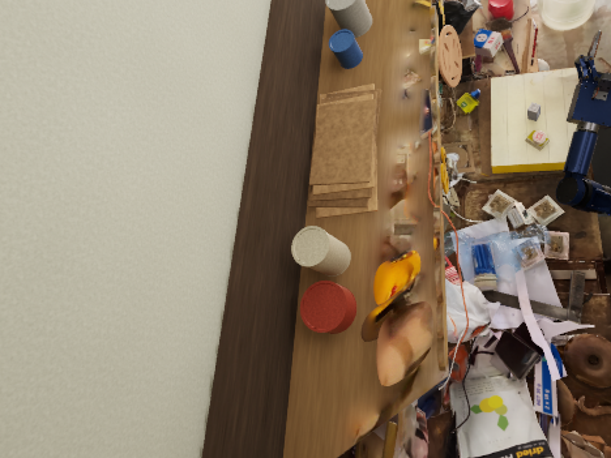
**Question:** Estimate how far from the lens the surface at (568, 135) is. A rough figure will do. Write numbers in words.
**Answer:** One hundred four centimetres

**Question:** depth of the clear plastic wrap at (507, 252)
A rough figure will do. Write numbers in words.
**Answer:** One hundred two centimetres

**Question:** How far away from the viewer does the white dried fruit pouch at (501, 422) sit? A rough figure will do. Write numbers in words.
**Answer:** Ninety-one centimetres

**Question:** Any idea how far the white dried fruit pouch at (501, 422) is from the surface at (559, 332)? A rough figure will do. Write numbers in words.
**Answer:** Twenty-six centimetres

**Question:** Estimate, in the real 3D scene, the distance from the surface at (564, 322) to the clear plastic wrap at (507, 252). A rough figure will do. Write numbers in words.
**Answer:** Twenty-one centimetres

